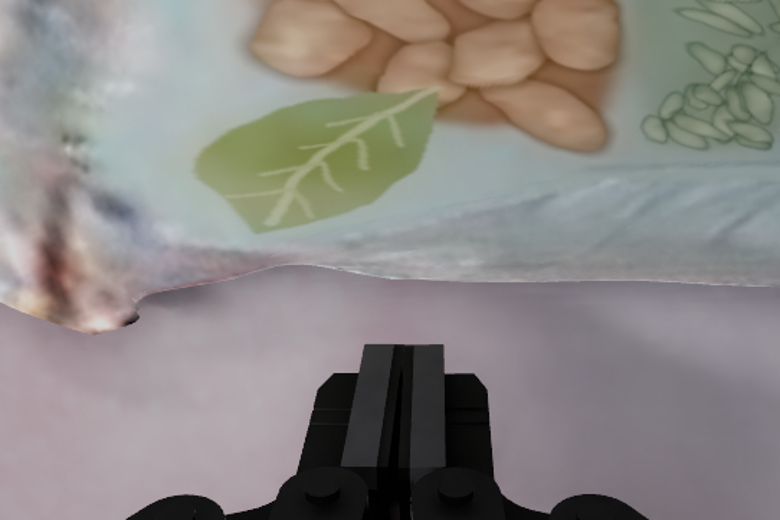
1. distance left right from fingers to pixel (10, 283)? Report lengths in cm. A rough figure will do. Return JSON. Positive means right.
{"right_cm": -8}
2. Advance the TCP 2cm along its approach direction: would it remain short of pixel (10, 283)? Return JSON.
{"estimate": true}
